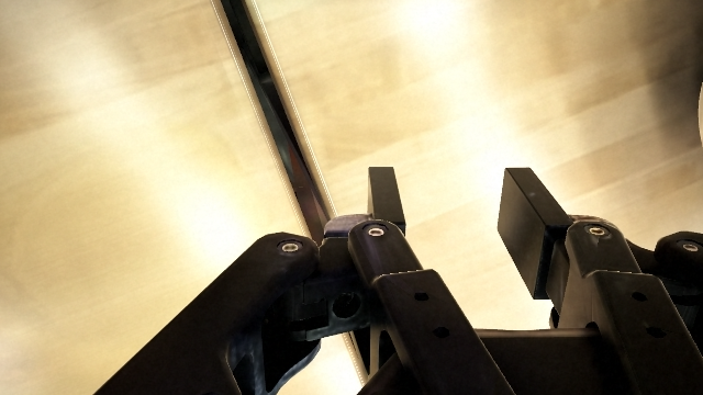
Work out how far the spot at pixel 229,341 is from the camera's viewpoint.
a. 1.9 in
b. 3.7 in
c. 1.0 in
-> b.
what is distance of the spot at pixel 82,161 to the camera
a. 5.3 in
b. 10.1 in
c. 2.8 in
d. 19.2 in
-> b.
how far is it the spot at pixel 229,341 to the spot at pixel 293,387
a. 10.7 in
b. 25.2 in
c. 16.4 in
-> a.
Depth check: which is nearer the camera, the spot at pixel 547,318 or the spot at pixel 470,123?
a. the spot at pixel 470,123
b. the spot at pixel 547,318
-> a.
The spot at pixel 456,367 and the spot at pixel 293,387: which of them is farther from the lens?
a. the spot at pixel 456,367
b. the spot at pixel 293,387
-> b.
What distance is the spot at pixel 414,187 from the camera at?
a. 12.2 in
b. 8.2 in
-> a.
